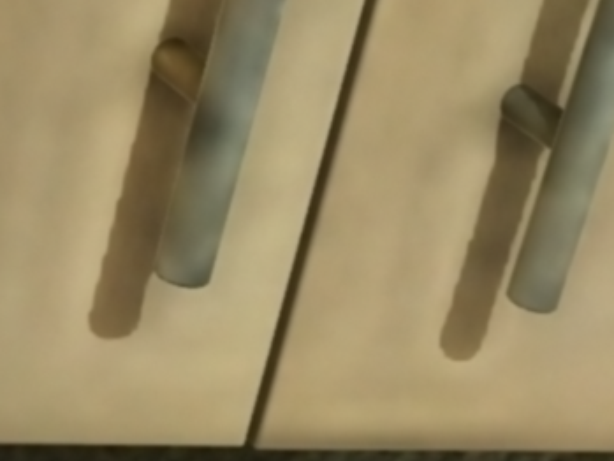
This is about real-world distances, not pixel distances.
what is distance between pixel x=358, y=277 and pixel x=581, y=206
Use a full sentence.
In the real scene, pixel x=358, y=277 and pixel x=581, y=206 are separated by 5.5 centimetres, point to point.
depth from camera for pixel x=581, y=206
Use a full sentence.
In camera coordinates, pixel x=581, y=206 has a depth of 61.1 centimetres.
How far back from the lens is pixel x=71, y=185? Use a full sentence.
The distance from the camera to pixel x=71, y=185 is 58.3 centimetres.
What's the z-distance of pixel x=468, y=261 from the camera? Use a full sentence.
The camera depth at pixel x=468, y=261 is 64.4 centimetres.
